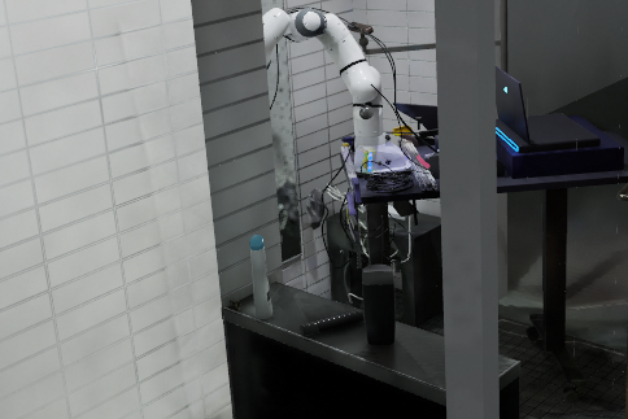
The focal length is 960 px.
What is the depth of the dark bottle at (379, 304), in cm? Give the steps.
Physical size ≈ 20.2 cm
Opposite edges: (377, 264), (381, 344)
Size in pixels = √((381 - 377)² + (344 - 264)²) = 80 px
Depth = focal length × physical size / size in pixels = 960 × 20.2 / 80 = 242.4 cm
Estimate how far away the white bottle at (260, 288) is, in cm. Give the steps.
Physical size ≈ 22.6 cm
Opposite edges: (257, 234), (263, 319)
Size in pixels = √((263 - 257)² + (319 - 234)²) = 85 px
Depth = focal length × physical size / size in pixels = 960 × 22.6 / 85 = 255.2 cm
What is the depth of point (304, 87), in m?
4.373
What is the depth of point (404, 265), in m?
4.321
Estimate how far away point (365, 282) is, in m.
2.310
